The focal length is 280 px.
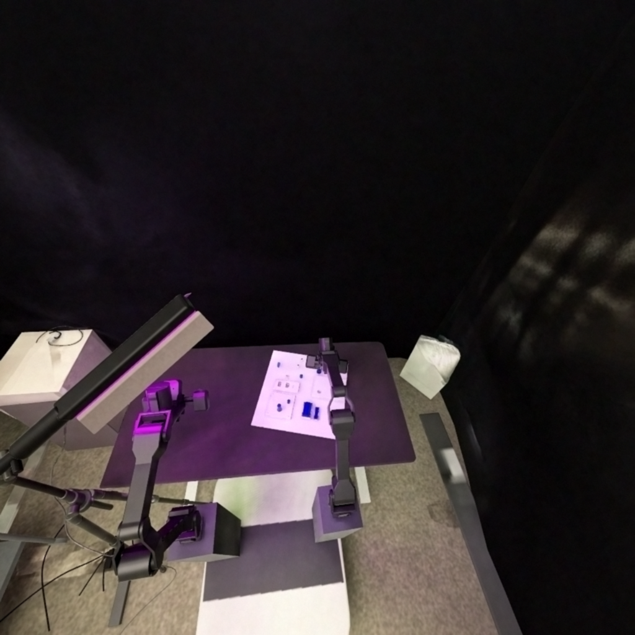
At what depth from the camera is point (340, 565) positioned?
51.09 inches

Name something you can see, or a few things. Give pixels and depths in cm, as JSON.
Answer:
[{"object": "black bar light", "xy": [120, 380], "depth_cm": 62.1}, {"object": "white boxy block", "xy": [436, 370], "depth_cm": 203.9}]

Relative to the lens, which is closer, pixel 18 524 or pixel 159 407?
pixel 159 407

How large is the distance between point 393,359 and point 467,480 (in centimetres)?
98.9

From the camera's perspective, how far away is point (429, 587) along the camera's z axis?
58.17 inches

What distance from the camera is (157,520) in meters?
1.602

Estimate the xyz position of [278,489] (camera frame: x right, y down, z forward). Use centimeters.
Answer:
(-21.3, 93.0, 148.8)

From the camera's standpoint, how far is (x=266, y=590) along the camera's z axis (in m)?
1.229

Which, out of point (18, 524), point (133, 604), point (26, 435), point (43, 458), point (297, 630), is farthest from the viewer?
point (43, 458)

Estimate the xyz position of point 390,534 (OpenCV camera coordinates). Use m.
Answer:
(0.429, 1.275, 1.620)

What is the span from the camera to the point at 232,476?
1028 mm

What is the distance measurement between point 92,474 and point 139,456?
1630 mm

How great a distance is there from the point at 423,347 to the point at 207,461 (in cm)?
159.6

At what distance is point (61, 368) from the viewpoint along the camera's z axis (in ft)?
4.958

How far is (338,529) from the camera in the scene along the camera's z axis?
37.13 inches

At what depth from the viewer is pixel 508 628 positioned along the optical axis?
4.528 ft

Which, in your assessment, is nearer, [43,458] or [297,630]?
[297,630]

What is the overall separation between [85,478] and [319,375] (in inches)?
65.89
